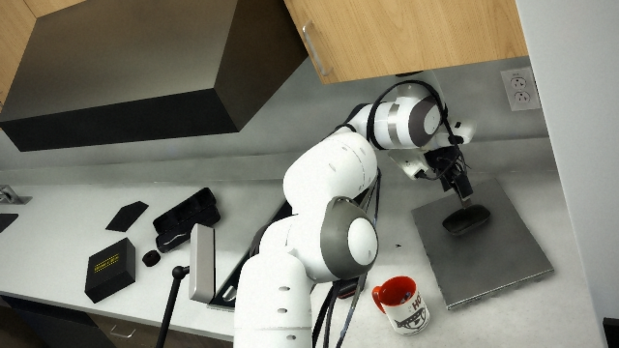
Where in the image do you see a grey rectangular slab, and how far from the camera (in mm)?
(514,246), 1296 mm

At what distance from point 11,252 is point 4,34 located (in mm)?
1149

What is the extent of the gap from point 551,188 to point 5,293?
192.2 centimetres

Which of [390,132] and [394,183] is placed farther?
[394,183]

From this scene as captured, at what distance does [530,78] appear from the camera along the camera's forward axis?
135.3 cm

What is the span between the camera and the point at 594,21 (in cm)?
43.1

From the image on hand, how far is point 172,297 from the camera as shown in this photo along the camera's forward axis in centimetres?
107.8

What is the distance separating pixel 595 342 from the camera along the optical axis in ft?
3.486

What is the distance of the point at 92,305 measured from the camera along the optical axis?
1.863 meters

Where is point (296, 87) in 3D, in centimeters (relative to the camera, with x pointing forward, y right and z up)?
(172.2, -3.8, 25.0)

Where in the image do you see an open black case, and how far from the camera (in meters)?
(168, 229), 1.989 meters

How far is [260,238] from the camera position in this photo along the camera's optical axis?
0.939m

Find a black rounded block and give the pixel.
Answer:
[460, 221]

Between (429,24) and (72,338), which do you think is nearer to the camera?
(429,24)

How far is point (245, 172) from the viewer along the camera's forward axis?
2085 mm

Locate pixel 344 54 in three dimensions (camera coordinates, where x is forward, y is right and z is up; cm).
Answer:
(112.3, 6.7, 22.5)

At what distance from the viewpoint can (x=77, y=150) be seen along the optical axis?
2579 millimetres

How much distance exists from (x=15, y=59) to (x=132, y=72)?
2.481 feet

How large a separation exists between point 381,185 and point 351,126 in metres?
0.588
